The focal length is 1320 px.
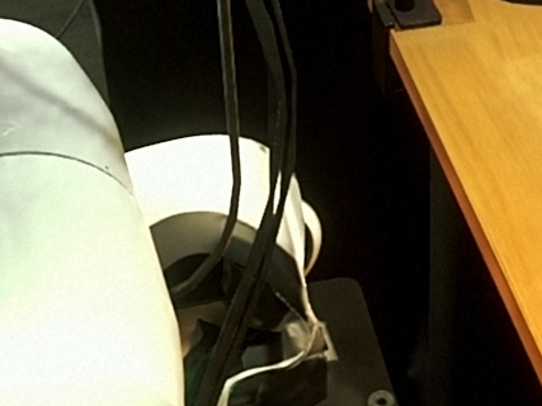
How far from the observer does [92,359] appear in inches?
17.55

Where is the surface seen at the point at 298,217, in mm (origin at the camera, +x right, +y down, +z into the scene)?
(17, 9, 818)

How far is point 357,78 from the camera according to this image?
1419 millimetres

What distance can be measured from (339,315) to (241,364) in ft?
0.29

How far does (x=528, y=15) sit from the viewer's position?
1253 mm

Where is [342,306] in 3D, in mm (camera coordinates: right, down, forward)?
(55, 81, 1026)

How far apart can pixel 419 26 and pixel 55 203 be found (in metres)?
0.81

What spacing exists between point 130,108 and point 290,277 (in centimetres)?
55.8

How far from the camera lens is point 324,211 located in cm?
153.2

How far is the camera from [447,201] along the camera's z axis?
1.43 meters

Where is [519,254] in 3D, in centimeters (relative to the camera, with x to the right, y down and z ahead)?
(19.3, 4.0, 102.7)

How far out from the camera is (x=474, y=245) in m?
1.64

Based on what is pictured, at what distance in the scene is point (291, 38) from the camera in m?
1.36

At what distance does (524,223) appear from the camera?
1.05 metres

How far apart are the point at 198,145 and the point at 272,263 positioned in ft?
0.28

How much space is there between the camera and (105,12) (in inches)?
49.08
